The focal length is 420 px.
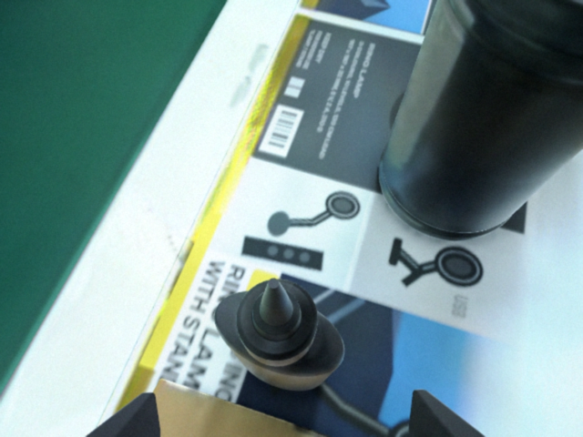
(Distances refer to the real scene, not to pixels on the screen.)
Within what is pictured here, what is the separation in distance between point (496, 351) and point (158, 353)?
0.621ft

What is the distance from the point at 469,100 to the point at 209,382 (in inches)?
7.39

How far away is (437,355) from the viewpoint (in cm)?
23.7

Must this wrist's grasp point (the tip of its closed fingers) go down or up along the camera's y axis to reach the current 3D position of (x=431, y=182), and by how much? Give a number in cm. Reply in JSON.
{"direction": "up", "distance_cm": 6.5}

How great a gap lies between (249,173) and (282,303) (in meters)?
0.186

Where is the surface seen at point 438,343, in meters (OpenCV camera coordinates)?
(0.083, 0.071, 0.239)

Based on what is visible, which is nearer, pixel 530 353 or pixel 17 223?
pixel 530 353

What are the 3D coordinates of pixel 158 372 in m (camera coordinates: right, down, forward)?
(-0.072, 0.084, 0.231)

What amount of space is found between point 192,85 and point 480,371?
271 mm

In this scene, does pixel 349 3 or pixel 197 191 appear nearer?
pixel 197 191

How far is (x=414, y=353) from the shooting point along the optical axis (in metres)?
0.237

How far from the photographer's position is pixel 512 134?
167 millimetres

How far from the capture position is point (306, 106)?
1.025 ft

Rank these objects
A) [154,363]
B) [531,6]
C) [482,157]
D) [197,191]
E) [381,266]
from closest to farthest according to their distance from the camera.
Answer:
1. [531,6]
2. [482,157]
3. [154,363]
4. [381,266]
5. [197,191]

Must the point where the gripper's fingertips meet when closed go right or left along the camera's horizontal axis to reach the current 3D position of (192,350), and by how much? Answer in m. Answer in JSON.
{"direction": "left", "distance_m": 0.053}

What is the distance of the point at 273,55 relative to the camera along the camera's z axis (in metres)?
0.334

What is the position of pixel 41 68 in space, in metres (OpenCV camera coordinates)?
(-0.198, -0.118, 0.335)

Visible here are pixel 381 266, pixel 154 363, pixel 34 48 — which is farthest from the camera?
pixel 34 48

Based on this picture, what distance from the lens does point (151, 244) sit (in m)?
0.264

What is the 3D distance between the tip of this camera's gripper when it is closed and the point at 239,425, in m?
0.132

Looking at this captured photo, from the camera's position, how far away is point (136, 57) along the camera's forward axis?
0.341 m

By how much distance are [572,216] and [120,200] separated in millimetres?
294

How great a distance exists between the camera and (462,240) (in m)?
0.261

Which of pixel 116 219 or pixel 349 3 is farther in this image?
pixel 349 3

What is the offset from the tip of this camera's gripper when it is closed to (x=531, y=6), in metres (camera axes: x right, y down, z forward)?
(0.073, -0.110, 0.024)

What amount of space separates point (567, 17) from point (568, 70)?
0.062 ft

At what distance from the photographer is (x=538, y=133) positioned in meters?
0.163
